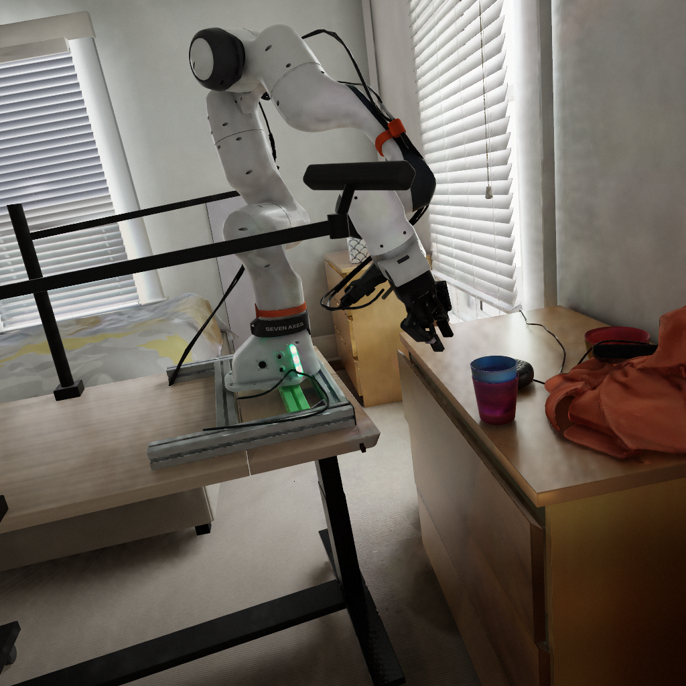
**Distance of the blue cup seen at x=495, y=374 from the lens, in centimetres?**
Around 84.5 cm.

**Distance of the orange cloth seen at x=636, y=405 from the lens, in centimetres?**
Around 76.4 cm.

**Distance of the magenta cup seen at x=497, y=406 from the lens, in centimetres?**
Around 86.7 cm.

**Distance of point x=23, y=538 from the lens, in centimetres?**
Around 178.6 cm.

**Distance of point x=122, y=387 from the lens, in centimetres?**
Around 140.4 cm.

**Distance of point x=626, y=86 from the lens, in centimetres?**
Around 111.1 cm.

